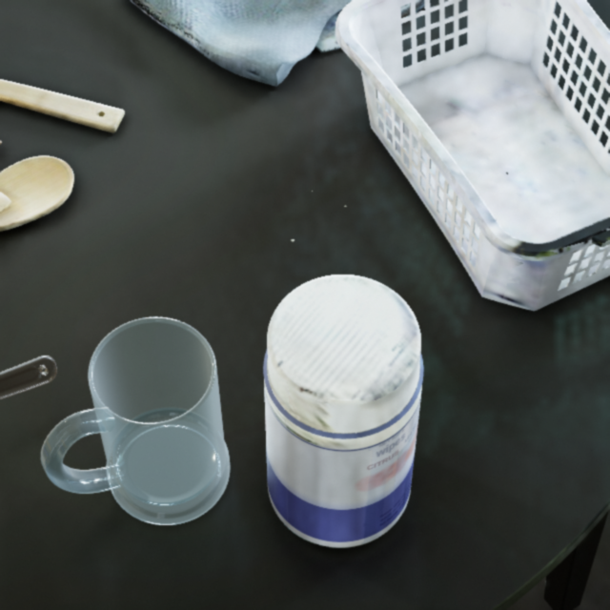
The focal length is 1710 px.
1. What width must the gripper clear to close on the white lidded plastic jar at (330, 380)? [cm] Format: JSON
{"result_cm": 10.6}
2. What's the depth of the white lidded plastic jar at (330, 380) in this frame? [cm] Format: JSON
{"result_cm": 111.0}
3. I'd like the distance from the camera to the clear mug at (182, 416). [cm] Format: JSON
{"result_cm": 116.5}
